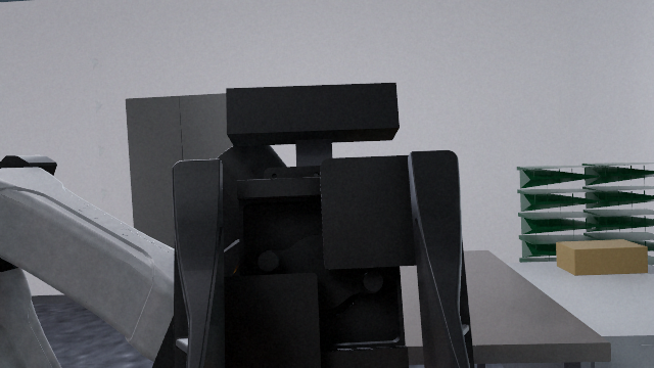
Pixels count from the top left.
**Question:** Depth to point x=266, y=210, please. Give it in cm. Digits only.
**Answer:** 24.9

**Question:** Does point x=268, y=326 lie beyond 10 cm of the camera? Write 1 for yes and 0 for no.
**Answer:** 1

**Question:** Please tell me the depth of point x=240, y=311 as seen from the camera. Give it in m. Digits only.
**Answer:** 0.221

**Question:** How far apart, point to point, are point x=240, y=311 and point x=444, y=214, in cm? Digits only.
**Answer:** 9.6

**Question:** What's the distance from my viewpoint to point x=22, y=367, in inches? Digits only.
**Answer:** 14.9

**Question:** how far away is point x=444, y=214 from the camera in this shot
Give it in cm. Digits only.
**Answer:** 21.0

